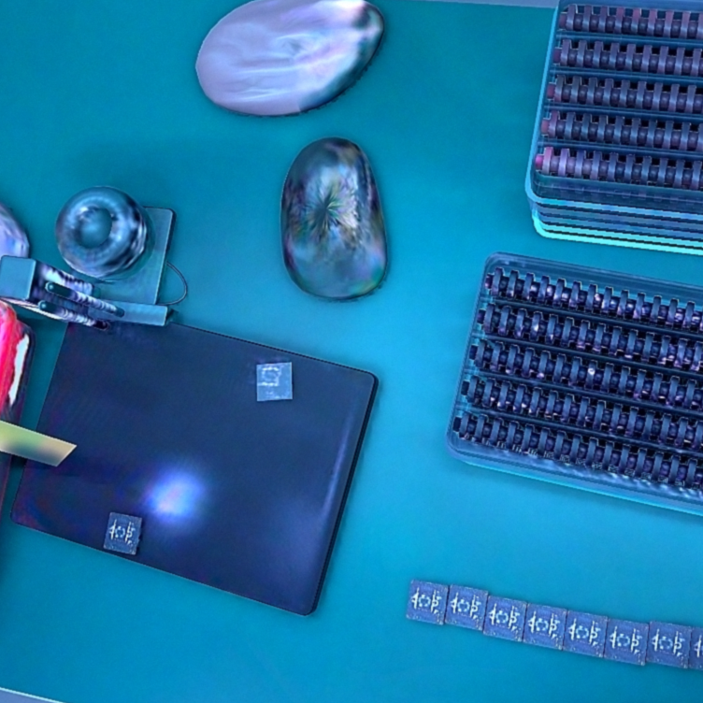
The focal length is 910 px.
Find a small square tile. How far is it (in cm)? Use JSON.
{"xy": [267, 377], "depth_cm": 93.7}
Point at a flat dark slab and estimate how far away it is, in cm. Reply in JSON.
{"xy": [166, 433], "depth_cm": 95.3}
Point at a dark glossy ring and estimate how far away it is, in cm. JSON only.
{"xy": [117, 233], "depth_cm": 94.6}
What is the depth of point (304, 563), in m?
0.910
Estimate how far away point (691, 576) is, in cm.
85.8
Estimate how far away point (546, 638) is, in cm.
87.0
